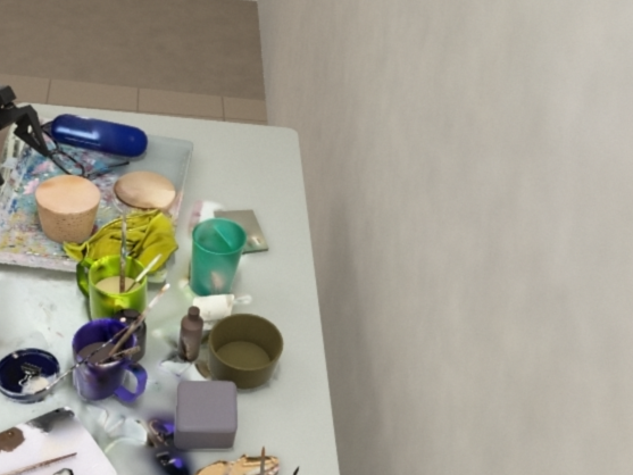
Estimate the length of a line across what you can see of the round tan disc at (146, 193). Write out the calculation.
Actual size ≈ 10.9 cm
Opposite edges: (112, 193), (175, 193)
Size in pixels = 175 - 112 = 63 px
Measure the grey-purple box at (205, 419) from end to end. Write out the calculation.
Actual size ≈ 9.5 cm
Opposite edges: (205, 380), (205, 448)
Size in pixels = 448 - 380 = 68 px
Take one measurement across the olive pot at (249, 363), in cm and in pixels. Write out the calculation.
Actual size ≈ 11.2 cm
Opposite edges: (209, 336), (278, 364)
Size in pixels = √((278 - 209)² + (364 - 336)²) = 74 px
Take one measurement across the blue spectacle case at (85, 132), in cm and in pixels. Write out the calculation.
Actual size ≈ 17.8 cm
Opposite edges: (51, 126), (147, 145)
Size in pixels = √((147 - 51)² + (145 - 126)²) = 98 px
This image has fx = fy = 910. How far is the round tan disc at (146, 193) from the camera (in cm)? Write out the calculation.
Distance = focal length × actual size / size in pixels = 910 × 10.9 / 63 = 157.4 cm
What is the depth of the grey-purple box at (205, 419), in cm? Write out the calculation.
Distance = focal length × actual size / size in pixels = 910 × 9.5 / 68 = 127.1 cm
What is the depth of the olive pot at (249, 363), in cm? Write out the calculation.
Distance = focal length × actual size / size in pixels = 910 × 11.2 / 74 = 137.7 cm
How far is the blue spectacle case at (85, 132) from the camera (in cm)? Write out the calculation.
Distance = focal length × actual size / size in pixels = 910 × 17.8 / 98 = 165.3 cm
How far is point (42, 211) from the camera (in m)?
1.48
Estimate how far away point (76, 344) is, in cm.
129.3
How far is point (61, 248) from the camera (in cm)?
151.1
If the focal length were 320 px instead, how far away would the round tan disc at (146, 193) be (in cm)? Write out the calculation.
Distance = focal length × actual size / size in pixels = 320 × 10.9 / 63 = 55.4 cm
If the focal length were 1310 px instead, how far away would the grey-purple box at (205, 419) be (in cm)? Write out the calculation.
Distance = focal length × actual size / size in pixels = 1310 × 9.5 / 68 = 183.0 cm
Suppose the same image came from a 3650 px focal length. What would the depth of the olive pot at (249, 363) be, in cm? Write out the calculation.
Distance = focal length × actual size / size in pixels = 3650 × 11.2 / 74 = 552.4 cm
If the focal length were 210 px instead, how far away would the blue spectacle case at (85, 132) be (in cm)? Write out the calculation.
Distance = focal length × actual size / size in pixels = 210 × 17.8 / 98 = 38.1 cm
